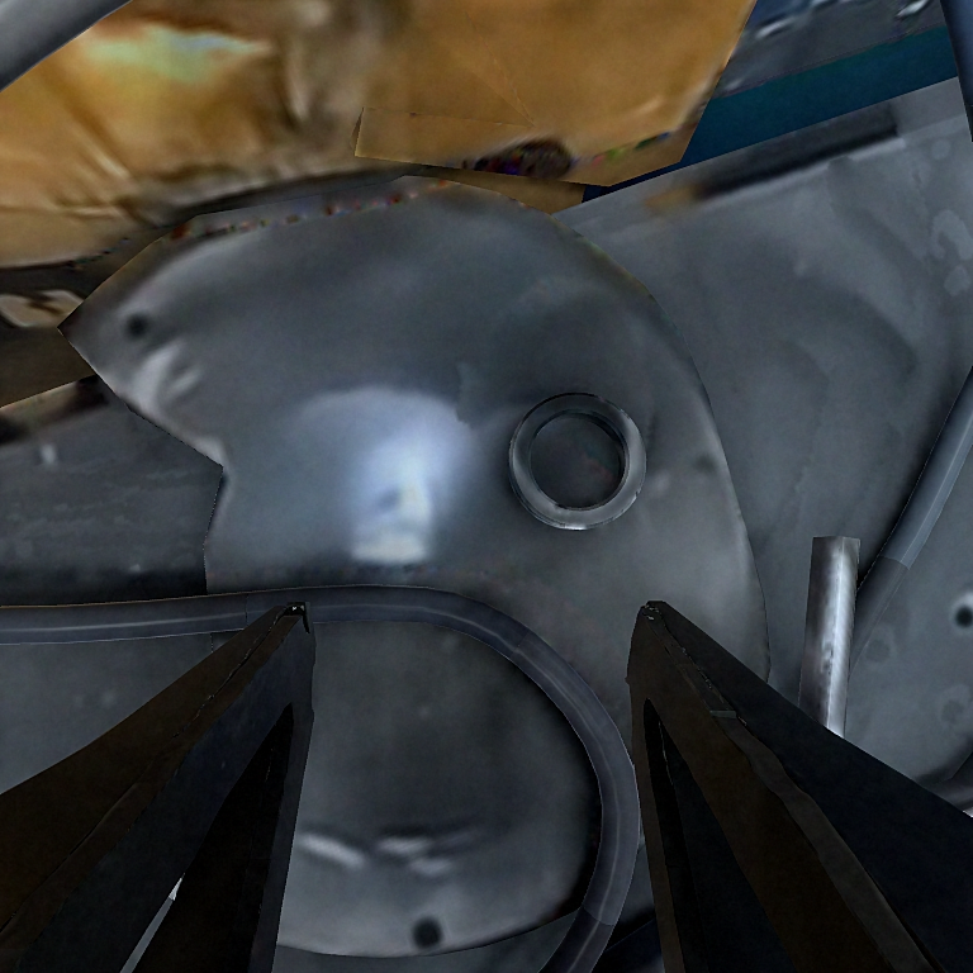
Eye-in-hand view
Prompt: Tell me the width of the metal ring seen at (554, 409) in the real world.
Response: 3.2 cm

